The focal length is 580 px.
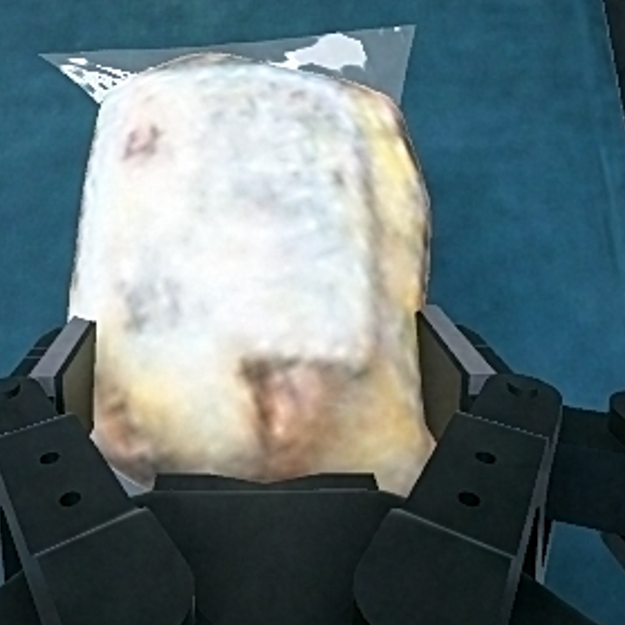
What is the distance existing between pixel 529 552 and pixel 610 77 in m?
0.229

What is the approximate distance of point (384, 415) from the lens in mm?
139

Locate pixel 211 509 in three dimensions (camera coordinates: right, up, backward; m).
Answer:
(-0.014, -0.023, -0.082)

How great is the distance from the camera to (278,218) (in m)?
0.136

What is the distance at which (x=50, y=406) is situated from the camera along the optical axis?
9.9 centimetres

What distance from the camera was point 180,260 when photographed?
0.132 metres

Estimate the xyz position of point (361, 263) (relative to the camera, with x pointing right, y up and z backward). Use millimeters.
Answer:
(10, 14, -139)

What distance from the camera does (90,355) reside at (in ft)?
0.423

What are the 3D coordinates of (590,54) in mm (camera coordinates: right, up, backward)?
(120, 116, -251)

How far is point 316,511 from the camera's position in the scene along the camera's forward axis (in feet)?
0.273

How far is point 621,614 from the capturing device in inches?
8.91

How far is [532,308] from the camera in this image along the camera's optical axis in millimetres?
236

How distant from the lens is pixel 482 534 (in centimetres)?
7.3
